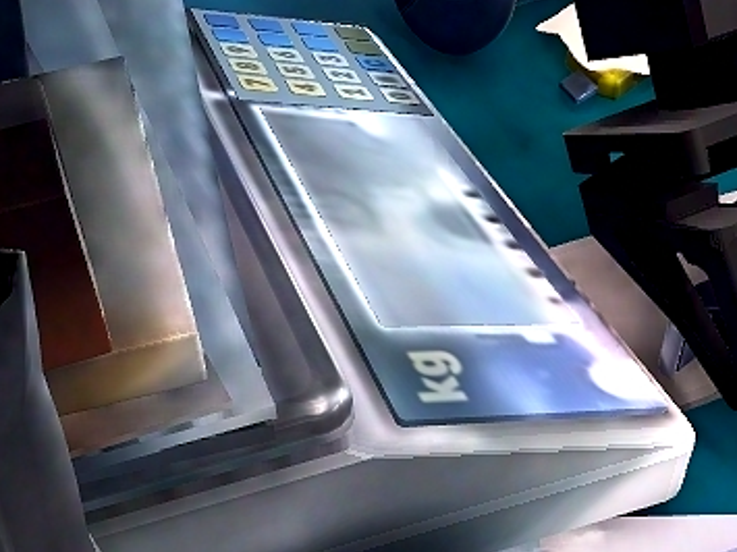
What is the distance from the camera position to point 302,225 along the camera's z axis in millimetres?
374

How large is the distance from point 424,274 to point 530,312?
3.7 centimetres

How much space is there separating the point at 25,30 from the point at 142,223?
0.174 metres

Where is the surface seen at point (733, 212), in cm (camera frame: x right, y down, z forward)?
(10.3, -1.8, 32.1)

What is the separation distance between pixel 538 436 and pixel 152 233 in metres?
0.126

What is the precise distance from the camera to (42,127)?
23.8cm

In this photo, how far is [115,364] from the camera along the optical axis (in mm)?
259

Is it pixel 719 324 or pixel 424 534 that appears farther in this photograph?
pixel 719 324

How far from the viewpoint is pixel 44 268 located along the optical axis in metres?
0.230

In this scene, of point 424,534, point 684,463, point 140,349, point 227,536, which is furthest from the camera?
point 684,463

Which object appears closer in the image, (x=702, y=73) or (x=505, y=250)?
(x=702, y=73)

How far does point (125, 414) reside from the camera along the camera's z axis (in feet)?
0.868

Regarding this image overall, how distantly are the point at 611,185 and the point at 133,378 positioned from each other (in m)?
0.170

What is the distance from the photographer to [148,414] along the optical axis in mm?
264

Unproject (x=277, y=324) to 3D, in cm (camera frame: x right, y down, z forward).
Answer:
(-2.6, 1.4, 30.6)

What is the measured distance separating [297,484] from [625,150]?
0.138 m

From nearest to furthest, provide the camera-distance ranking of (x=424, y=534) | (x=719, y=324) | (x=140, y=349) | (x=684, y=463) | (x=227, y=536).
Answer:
(x=140, y=349) → (x=227, y=536) → (x=424, y=534) → (x=684, y=463) → (x=719, y=324)

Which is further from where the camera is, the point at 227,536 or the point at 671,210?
the point at 671,210

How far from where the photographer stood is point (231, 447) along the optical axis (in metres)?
0.271

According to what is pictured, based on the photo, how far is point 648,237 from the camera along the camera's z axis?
35.5cm

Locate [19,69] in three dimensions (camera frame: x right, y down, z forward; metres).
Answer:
(-0.126, -0.075, 0.382)

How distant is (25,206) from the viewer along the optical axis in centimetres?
21.9

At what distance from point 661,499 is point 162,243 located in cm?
17.9
